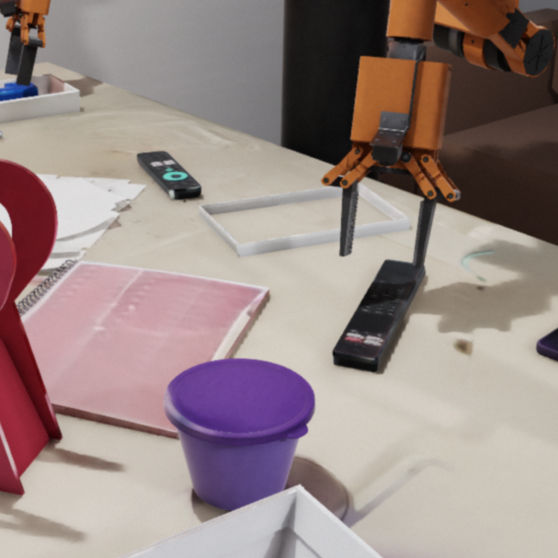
From the lens, pixel (298, 265) is about 122.0 cm away.
The straight-line distance between the long black remote near (367, 321) and pixel (298, 265) is 17.5 cm.
The camera sees the long black remote near (367, 321) at a depth of 106.7 cm.
Looking through the camera, pixel (525, 385) is about 99.2 cm away.
